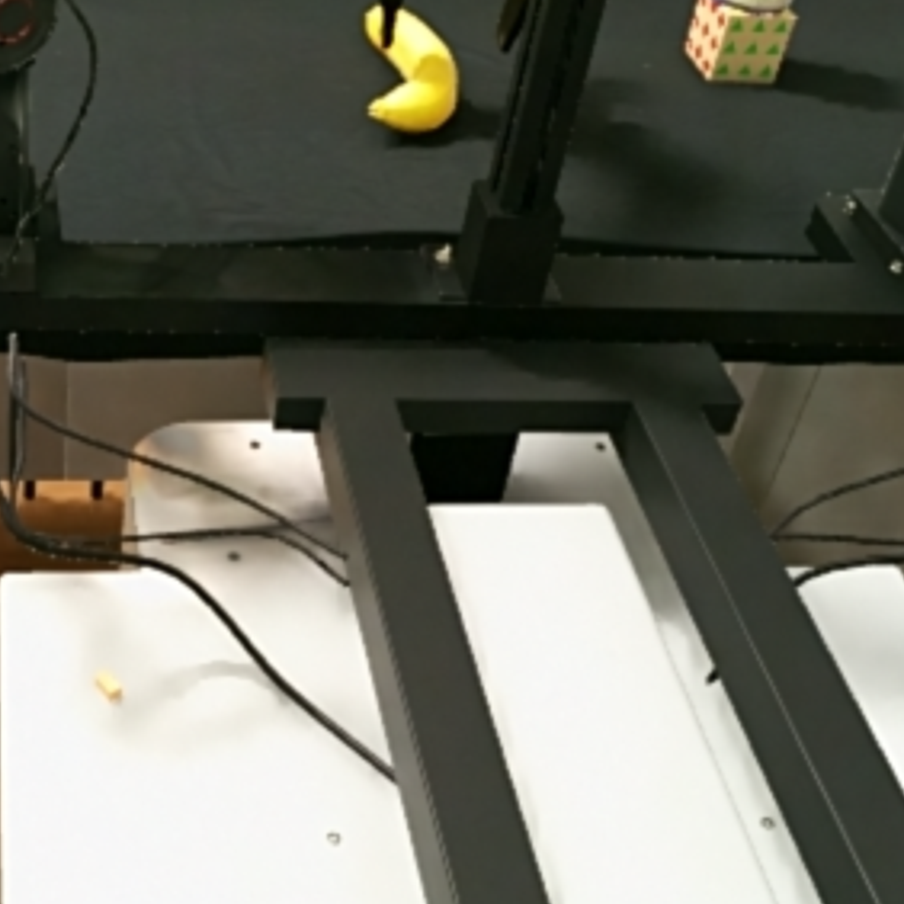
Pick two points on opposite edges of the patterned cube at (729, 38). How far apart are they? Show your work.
Real span ≈ 7.3 cm
Endpoints: (692, 27), (781, 55)
Apparent span = √((781 − 692)² + (55 − 27)²) = 93 px
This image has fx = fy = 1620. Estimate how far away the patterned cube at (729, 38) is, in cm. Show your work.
Distance from the camera = focal length × real span / apparent span = 1620 × 7.3 / 93 = 127.2 cm
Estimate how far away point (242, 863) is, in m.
0.81
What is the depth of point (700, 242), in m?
1.10
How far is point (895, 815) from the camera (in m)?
0.71
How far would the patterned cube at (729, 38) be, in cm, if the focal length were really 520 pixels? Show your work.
Distance from the camera = focal length × real span / apparent span = 520 × 7.3 / 93 = 40.8 cm
